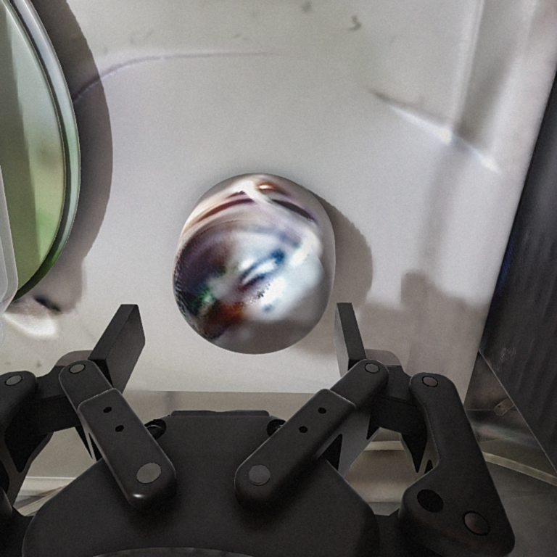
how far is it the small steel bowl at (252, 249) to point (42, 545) 13.1 centimeters.
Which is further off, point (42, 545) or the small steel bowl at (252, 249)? The small steel bowl at (252, 249).
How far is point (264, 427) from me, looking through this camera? 12.1 centimeters.
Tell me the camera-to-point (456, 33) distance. 20.4 centimeters.
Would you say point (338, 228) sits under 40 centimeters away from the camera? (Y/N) Y.
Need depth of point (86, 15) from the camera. 20.6 centimeters.
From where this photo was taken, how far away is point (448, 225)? 24.5 centimeters.
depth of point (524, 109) 20.1 centimeters.
